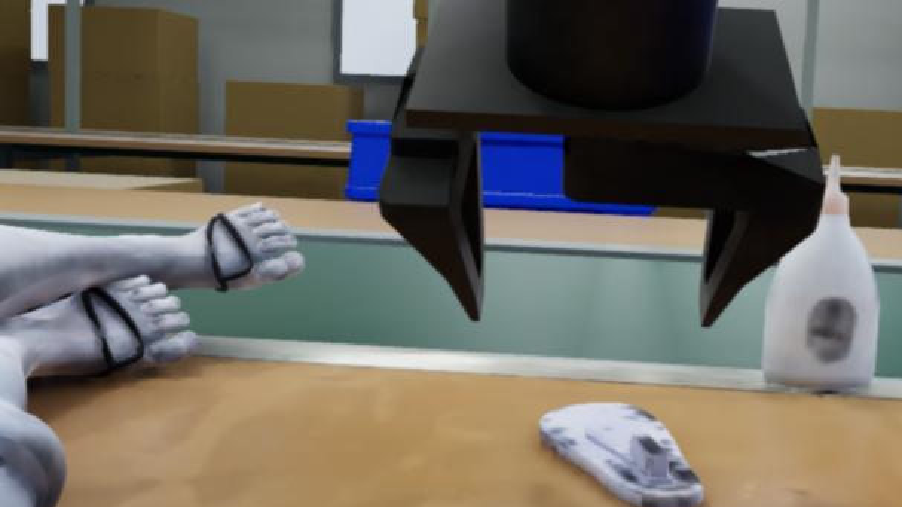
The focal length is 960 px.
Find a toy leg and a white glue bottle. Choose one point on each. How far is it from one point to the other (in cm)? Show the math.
Toy leg: at (250, 231), depth ≈ 47.4 cm
White glue bottle: at (829, 318), depth ≈ 44.1 cm
Gap across the image ≈ 27.9 cm
Depth gap = 47.4 - 44.1 = 3.3 cm
Straight-line distance = √(gap across the image² + depth gap²) = √(27.9² + 3.3²) = 28.1 cm
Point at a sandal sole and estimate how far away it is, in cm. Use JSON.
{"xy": [593, 431], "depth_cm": 35.0}
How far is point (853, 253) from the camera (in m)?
0.444
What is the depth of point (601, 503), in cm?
30.5
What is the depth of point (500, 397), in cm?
41.7
